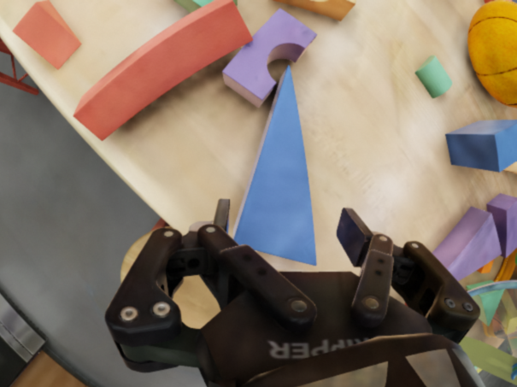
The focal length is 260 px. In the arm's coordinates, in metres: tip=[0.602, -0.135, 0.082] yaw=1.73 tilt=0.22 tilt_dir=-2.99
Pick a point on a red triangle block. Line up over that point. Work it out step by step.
Red triangle block: pixel (46, 26)
Where the gripper would land: (278, 202)
Gap right in the picture ≈ -0.233 m
Gap up in the picture ≈ 0.163 m
Picture right, in the arm's axes = (cos(yaw), sin(yaw)) = (cos(1.73), sin(1.73)) = (-0.159, 0.987)
Picture up, in the arm's axes = (-sin(yaw), cos(yaw)) = (-0.987, -0.159)
Move = gap right * picture right + gap up * picture up = -0.233 * (-0.159, 0.987) + 0.163 * (-0.987, -0.159) = (-0.124, -0.256) m
New position = tip + move = (0.602, -0.135) + (-0.124, -0.256) = (0.478, -0.391) m
Length of the move = sqrt((-0.124)^2 + (-0.256)^2) = 0.284 m
Lined up before moving (within 0.02 m)? 0.284 >= 0.02, so no
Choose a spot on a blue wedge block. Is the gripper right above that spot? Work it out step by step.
Blue wedge block: pixel (278, 158)
Where the gripper would land: (278, 202)
Gap right in the picture ≈ -0.003 m
Gap up in the picture ≈ 0.033 m
Picture right, in the arm's axes = (cos(yaw), sin(yaw)) = (cos(1.73), sin(1.73)) = (-0.159, 0.987)
Picture up, in the arm's axes = (-sin(yaw), cos(yaw)) = (-0.987, -0.159)
Move = gap right * picture right + gap up * picture up = -0.003 * (-0.159, 0.987) + 0.033 * (-0.987, -0.159) = (-0.032, -0.008) m
New position = tip + move = (0.602, -0.135) + (-0.032, -0.008) = (0.570, -0.143) m
Length of the move = sqrt((-0.032)^2 + (-0.008)^2) = 0.033 m
Lined up (within 0.02 m)? 0.033 >= 0.02, so no
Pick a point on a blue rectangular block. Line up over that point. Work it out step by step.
Blue rectangular block: pixel (499, 137)
Where the gripper would land: (278, 202)
Gap right in the picture ≈ 0.203 m
Gap up in the picture ≈ 0.082 m
Picture right, in the arm's axes = (cos(yaw), sin(yaw)) = (cos(1.73), sin(1.73)) = (-0.159, 0.987)
Picture up, in the arm's axes = (-sin(yaw), cos(yaw)) = (-0.987, -0.159)
Move = gap right * picture right + gap up * picture up = 0.203 * (-0.159, 0.987) + 0.082 * (-0.987, -0.159) = (-0.113, 0.187) m
New position = tip + move = (0.602, -0.135) + (-0.113, 0.187) = (0.489, 0.052) m
Length of the move = sqrt((-0.113)^2 + 0.187^2) = 0.218 m
Lined up before moving (within 0.02 m)? 0.218 >= 0.02, so no
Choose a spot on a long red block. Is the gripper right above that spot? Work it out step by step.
Long red block: pixel (159, 60)
Where the gripper would land: (278, 202)
Gap right in the picture ≈ -0.094 m
Gap up in the picture ≈ 0.101 m
Picture right, in the arm's axes = (cos(yaw), sin(yaw)) = (cos(1.73), sin(1.73)) = (-0.159, 0.987)
Picture up, in the arm's axes = (-sin(yaw), cos(yaw)) = (-0.987, -0.159)
Move = gap right * picture right + gap up * picture up = -0.094 * (-0.159, 0.987) + 0.101 * (-0.987, -0.159) = (-0.085, -0.109) m
New position = tip + move = (0.602, -0.135) + (-0.085, -0.109) = (0.517, -0.244) m
Length of the move = sqrt((-0.085)^2 + (-0.109)^2) = 0.138 m
Lined up (within 0.02 m)? 0.138 >= 0.02, so no
